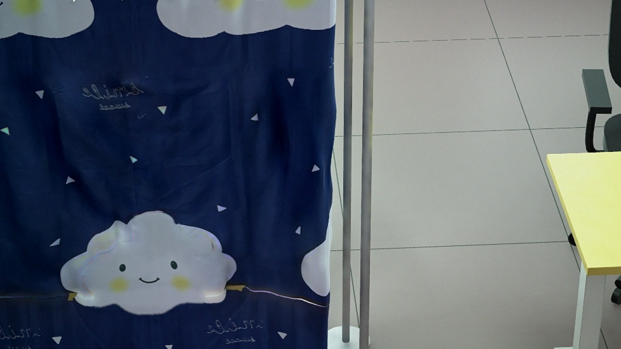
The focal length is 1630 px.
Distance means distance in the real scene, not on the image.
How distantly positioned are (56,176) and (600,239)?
5.003 ft

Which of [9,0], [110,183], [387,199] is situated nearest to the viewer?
[9,0]

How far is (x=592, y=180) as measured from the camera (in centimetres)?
480.7

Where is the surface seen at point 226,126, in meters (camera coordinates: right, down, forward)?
(-0.209, -0.120, 4.041)

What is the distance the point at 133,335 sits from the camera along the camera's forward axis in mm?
4414

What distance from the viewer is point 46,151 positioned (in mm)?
4062

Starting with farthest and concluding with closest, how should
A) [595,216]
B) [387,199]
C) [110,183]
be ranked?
[387,199] > [595,216] > [110,183]

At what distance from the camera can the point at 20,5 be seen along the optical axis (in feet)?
12.668

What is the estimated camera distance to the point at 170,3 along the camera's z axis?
12.583ft

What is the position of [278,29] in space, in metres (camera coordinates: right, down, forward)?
(-0.077, -0.350, 3.927)

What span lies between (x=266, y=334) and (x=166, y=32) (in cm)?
97.4

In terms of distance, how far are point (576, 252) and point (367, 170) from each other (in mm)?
1950

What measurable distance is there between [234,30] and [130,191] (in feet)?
1.770

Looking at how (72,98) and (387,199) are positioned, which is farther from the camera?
(387,199)

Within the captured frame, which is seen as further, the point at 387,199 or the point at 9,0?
the point at 387,199

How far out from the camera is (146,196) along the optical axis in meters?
4.157

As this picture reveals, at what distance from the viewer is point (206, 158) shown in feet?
13.437

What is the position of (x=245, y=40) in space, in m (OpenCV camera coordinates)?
(-0.159, -0.325, 3.941)

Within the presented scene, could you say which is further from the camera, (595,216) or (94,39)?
(595,216)

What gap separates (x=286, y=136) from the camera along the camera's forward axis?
4.130m

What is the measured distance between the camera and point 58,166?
409.7 cm

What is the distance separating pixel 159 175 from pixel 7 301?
584 mm

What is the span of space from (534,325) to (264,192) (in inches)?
61.95
